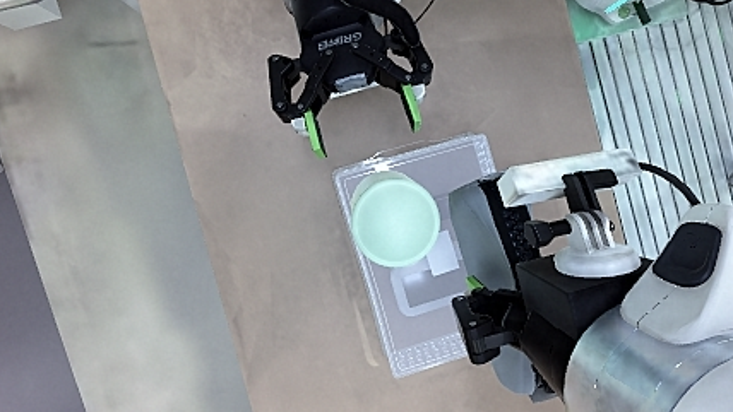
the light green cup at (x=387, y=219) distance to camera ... 23.4 centimetres
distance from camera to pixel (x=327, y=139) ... 46.1 centimetres
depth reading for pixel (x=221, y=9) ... 44.9 centimetres
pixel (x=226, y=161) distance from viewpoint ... 46.8 centimetres
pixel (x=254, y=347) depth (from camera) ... 49.1 centimetres
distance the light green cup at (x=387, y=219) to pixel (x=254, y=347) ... 36.3 centimetres
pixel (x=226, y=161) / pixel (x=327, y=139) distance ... 14.6 centimetres
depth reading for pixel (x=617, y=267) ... 14.6 centimetres
